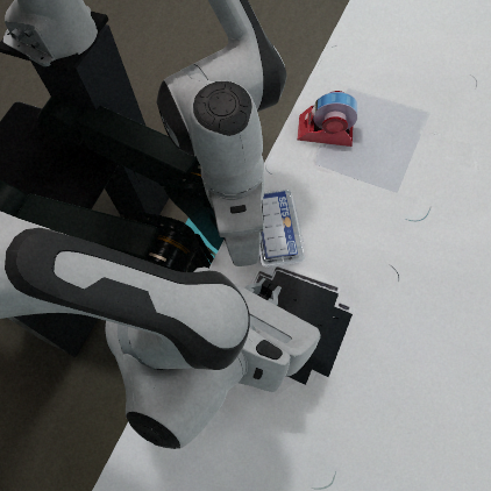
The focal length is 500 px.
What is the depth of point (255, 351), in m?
0.610
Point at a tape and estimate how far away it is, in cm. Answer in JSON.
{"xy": [329, 107], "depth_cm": 83.8}
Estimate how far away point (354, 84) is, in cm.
94.4
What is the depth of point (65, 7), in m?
1.011
